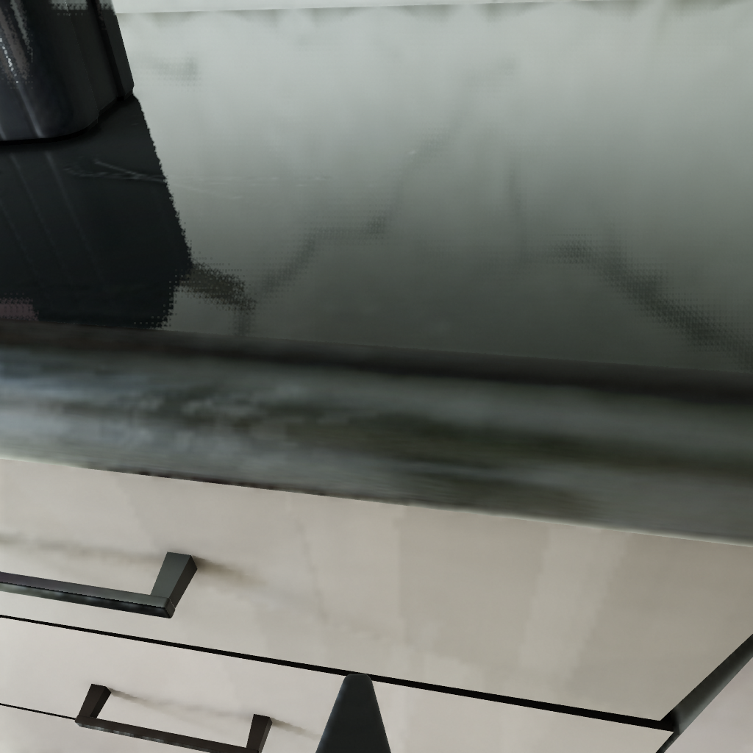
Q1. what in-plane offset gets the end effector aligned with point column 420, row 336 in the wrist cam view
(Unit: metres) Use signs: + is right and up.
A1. [0.015, 0.054]

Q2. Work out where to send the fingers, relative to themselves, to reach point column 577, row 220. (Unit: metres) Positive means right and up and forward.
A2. [0.074, 0.075, 0.125]

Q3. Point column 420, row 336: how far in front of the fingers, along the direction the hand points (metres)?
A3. 0.065

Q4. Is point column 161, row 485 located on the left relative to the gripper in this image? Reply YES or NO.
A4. YES

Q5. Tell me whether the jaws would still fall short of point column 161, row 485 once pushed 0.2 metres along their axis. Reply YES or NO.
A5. NO

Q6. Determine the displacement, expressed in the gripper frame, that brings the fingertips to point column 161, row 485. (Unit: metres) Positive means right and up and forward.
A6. [-0.081, -0.024, 0.107]

